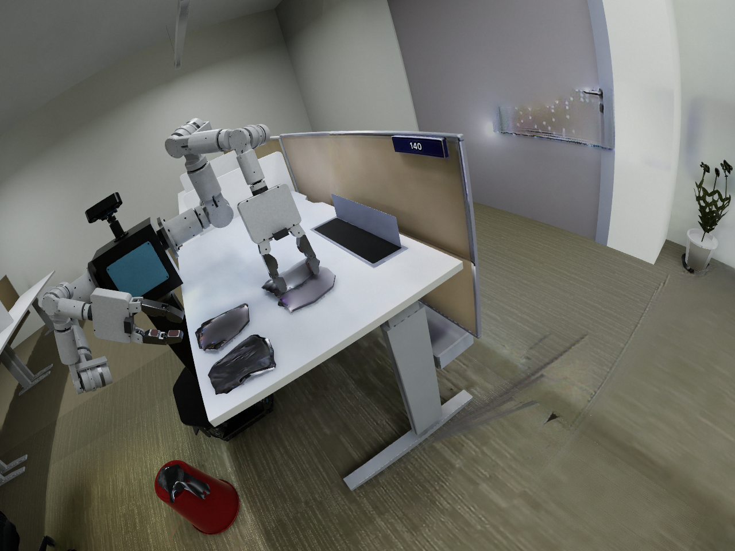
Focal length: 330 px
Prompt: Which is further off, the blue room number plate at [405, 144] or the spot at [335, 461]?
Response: The spot at [335, 461]

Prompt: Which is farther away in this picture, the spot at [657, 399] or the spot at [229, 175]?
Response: The spot at [229, 175]

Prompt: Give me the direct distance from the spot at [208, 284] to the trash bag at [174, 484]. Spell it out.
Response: Eight hundred twenty-nine millimetres

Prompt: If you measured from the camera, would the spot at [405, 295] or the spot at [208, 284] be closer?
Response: The spot at [405, 295]

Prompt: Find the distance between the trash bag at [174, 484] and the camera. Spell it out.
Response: Nine hundred fifty-eight millimetres

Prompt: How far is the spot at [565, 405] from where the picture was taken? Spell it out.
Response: One thousand one hundred ninety-two millimetres

